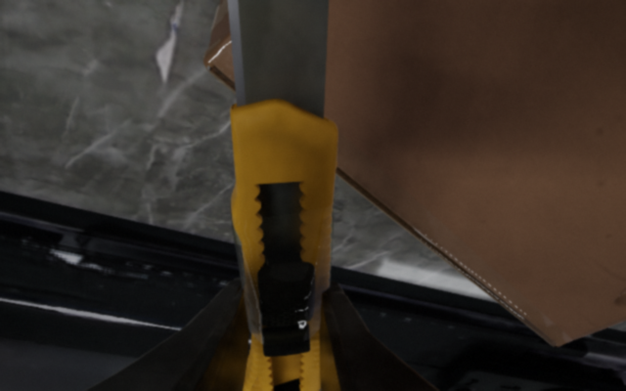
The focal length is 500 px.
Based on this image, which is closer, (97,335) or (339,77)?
(339,77)

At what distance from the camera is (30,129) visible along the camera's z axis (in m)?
0.251

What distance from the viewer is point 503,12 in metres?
0.151

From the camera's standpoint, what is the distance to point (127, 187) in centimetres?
28.0

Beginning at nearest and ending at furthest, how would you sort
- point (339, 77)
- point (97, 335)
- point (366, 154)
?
1. point (339, 77)
2. point (366, 154)
3. point (97, 335)

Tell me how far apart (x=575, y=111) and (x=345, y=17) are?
9.2cm

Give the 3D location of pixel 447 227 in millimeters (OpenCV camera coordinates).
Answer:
(59, 14, 218)

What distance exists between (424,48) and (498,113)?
4.0 cm

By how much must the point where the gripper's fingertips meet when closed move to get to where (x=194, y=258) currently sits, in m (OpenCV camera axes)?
(-0.073, 0.023, 0.199)

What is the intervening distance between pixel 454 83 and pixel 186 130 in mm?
142

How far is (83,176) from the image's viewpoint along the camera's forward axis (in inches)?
10.77

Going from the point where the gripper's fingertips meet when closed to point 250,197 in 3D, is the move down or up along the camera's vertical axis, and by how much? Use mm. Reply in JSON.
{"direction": "up", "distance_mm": 19}

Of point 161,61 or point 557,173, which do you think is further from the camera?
point 161,61

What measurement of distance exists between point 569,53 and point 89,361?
403mm

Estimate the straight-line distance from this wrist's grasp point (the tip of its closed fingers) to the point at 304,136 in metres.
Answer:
0.049

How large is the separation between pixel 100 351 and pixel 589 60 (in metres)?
0.384

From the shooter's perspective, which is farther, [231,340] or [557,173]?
[557,173]

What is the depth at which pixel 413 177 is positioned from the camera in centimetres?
19.7

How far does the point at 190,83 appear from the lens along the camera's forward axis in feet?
0.773

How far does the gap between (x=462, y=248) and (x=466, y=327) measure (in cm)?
18.6

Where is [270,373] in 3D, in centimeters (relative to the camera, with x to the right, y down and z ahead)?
(-1.3, 5.6, 15.7)

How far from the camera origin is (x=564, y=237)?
0.226 metres

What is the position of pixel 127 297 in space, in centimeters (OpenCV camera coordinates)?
(-13.0, 7.2, 34.7)

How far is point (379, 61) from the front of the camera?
0.530 ft

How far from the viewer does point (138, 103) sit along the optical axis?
0.242 meters

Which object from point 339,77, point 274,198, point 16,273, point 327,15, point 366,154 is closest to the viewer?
point 327,15

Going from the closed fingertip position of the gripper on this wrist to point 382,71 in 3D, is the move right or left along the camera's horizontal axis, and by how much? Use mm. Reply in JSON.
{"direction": "right", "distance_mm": 31}
